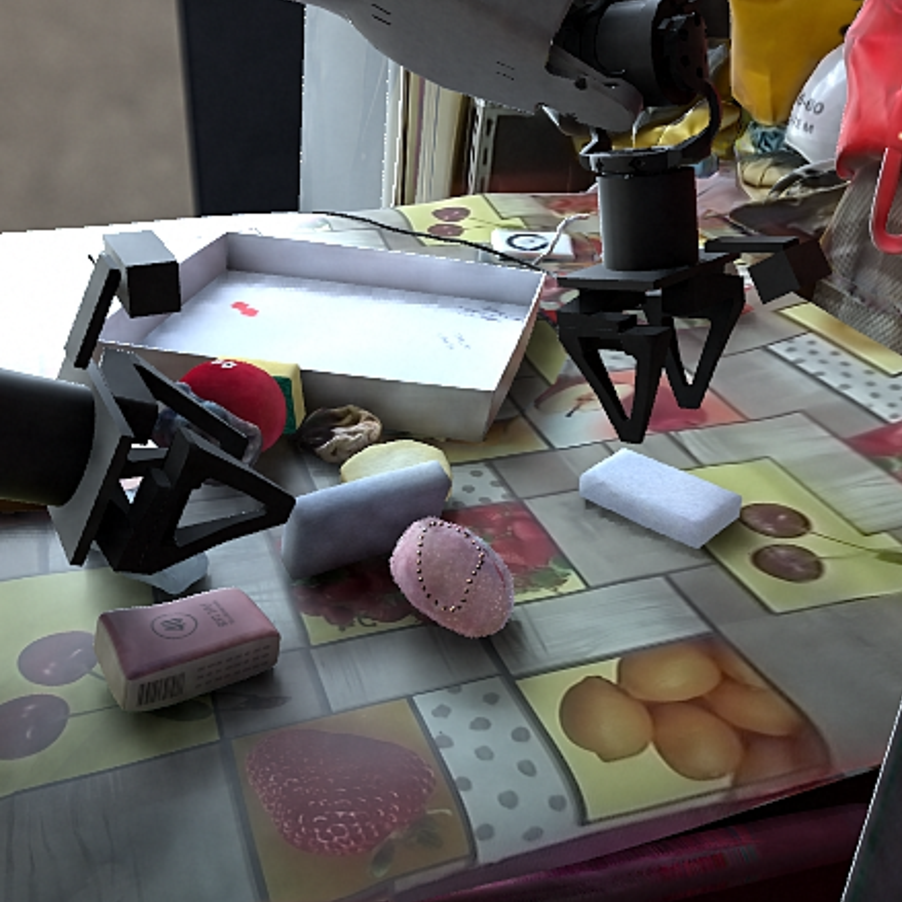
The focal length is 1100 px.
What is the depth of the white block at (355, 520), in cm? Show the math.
Real size: about 9.4 cm
Opposite edges: (281, 543), (447, 493)
Apparent size = sqrt((447 - 281)^2 + (543 - 493)^2) = 173 px
Depth = focal length * real size / apparent size = 1100 * 9.4 / 173 = 59.8 cm
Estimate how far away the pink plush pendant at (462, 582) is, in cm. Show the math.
Real size: about 6.7 cm
Opposite edges: (399, 540), (509, 613)
Apparent size = sqrt((509 - 399)^2 + (613 - 540)^2) = 132 px
Depth = focal length * real size / apparent size = 1100 * 6.7 / 132 = 55.8 cm
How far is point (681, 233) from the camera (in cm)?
62.4
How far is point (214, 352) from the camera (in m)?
0.851
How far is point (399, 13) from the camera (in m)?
0.597
